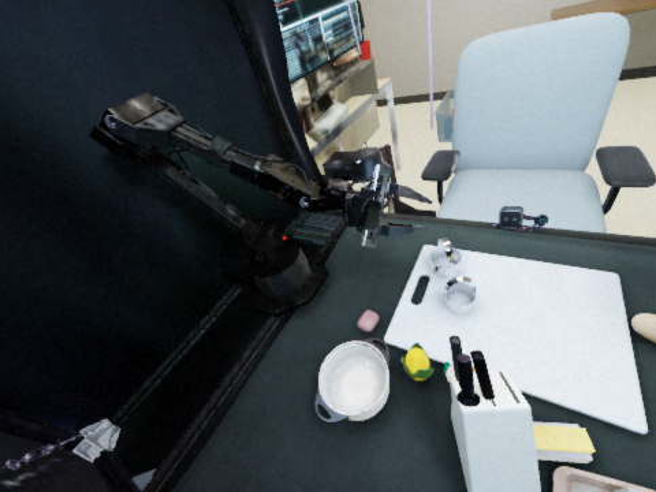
I want to know how far the pot near [351, 383] is from the spot at [164, 171]. I need it in cm. Don't use digits.
Answer: fifty centimetres
Depth reading at the cookie cutter near [444, 274] (cm)? Don't use digits.
Answer: fifty-five centimetres
From where this photo was taken, how far away is the pot near [351, 383] (cm)? Don't use digits.
Answer: forty-seven centimetres
Tell me which of the kitchen knife near [481, 376] and the spot at [234, 164] is more distant from the lens.
Answer: the spot at [234, 164]
Estimate how far from the lens the spot at [164, 171] is. I need it in cm. Don't use digits.
Answer: fifty centimetres
Estimate the true distance between the kitchen knife near [481, 376] and the cookie cutter near [444, 274]. I need it in cm. Don't use digits.
Answer: twenty-nine centimetres
